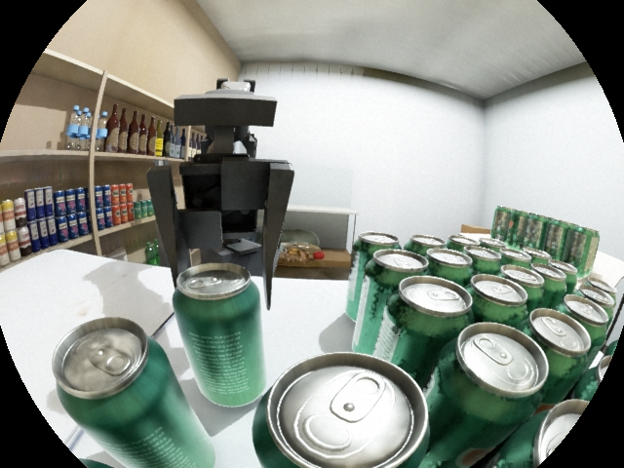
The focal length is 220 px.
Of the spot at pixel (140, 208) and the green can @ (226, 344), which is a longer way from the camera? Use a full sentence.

Between the spot at pixel (140, 208) and the green can @ (226, 344), the one lying at greater depth is the spot at pixel (140, 208).

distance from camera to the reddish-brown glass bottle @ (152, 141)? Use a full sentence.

Measured from the camera, the reddish-brown glass bottle @ (152, 141) is 1171 millimetres away.

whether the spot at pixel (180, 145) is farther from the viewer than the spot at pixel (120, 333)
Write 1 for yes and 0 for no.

1

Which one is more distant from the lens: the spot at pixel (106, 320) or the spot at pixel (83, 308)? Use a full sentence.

Checking the spot at pixel (106, 320) against the spot at pixel (83, 308), the farther from the camera turns out to be the spot at pixel (83, 308).

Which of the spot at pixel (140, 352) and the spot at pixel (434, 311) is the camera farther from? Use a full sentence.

Between the spot at pixel (140, 352) and the spot at pixel (434, 311), the one lying at greater depth is the spot at pixel (434, 311).

